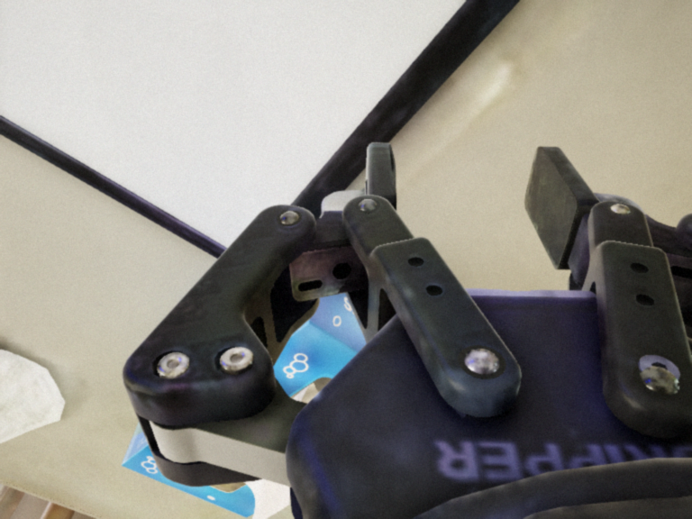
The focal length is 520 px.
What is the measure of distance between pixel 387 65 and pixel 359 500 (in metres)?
0.24

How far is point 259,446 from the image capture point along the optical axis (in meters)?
0.08

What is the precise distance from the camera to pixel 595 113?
0.974ft

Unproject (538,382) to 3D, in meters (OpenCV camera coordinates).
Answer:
(0.030, 0.019, 0.082)

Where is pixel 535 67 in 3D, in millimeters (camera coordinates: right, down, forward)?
(103, -105, 282)

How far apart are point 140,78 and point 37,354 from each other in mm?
306

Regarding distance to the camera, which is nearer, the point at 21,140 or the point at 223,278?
the point at 223,278

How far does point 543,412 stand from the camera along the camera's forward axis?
0.08m

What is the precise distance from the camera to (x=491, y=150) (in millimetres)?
315

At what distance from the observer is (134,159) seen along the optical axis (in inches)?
12.43

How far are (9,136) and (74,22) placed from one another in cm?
8.8

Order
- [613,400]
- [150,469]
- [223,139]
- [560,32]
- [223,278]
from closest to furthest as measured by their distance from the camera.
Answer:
1. [613,400]
2. [223,278]
3. [560,32]
4. [223,139]
5. [150,469]

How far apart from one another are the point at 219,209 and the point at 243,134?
58 mm

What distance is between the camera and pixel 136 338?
0.44 metres

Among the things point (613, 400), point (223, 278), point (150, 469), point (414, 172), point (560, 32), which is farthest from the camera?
point (150, 469)

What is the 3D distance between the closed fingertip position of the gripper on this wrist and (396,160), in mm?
158

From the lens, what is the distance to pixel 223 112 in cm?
29.2

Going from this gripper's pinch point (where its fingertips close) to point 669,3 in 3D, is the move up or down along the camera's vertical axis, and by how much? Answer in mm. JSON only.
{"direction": "up", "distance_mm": 98}

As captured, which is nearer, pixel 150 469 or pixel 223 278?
pixel 223 278

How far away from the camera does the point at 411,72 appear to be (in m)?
0.27

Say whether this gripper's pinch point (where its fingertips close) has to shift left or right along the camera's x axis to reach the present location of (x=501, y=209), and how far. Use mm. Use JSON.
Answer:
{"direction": "right", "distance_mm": 66}

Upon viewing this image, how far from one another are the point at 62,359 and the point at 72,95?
0.895 ft

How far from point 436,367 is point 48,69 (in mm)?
294

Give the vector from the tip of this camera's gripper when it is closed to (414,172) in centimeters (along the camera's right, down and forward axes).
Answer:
(0.7, -2.5, 15.9)

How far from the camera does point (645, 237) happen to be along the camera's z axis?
11.1 cm

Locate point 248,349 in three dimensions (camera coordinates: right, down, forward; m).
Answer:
(-0.016, 0.015, 0.086)

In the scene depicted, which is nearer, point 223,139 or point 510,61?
point 510,61
